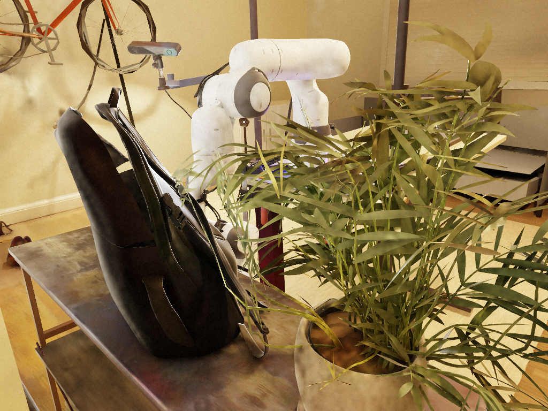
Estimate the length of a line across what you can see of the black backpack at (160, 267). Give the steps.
Actual size ≈ 44.7 cm
Opposite edges: (76, 109), (207, 354)
Size in the image = sqrt((207 - 76)^2 + (354 - 109)^2) = 278 px
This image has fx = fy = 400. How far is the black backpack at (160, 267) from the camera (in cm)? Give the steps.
Distance from the camera = focal length * actual size / size in the image = 400 * 44.7 / 278 = 64.3 cm
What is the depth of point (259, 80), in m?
0.96
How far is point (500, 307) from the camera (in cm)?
212.3
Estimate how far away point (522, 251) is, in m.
0.38
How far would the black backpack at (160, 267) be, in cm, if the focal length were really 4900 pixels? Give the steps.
Distance from the camera = focal length * actual size / size in the image = 4900 * 44.7 / 278 = 787.9 cm
